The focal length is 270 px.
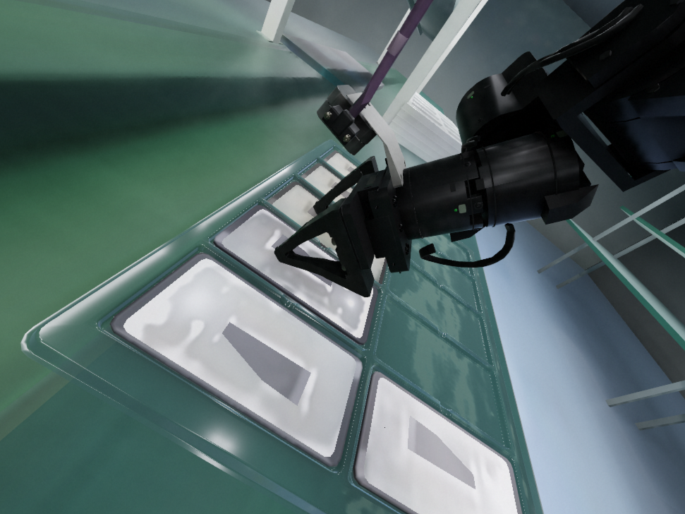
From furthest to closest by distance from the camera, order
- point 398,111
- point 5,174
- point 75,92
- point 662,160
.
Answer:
point 398,111
point 75,92
point 5,174
point 662,160

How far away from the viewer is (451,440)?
24.6 centimetres

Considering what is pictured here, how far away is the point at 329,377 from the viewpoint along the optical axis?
0.216m

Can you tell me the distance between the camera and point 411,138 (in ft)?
2.941

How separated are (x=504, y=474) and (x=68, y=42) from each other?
66.0 cm

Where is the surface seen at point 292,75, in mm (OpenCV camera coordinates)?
(-140, -498, 725)

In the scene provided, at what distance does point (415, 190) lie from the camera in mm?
190

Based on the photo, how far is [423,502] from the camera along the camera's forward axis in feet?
0.648

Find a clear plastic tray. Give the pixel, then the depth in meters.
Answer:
(422, 313), 0.355 meters

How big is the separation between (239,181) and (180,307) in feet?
0.618

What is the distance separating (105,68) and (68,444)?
1.304 ft

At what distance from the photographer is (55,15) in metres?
0.321

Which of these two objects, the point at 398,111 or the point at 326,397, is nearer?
the point at 326,397

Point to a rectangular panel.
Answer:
[303,363]

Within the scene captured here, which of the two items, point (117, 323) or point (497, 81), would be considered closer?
point (117, 323)

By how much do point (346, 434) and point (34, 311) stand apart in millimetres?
209

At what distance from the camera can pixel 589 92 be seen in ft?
0.420

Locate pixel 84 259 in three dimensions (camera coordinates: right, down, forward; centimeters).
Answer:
(-17.8, 0.1, 17.9)

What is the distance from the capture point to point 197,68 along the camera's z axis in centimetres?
44.4
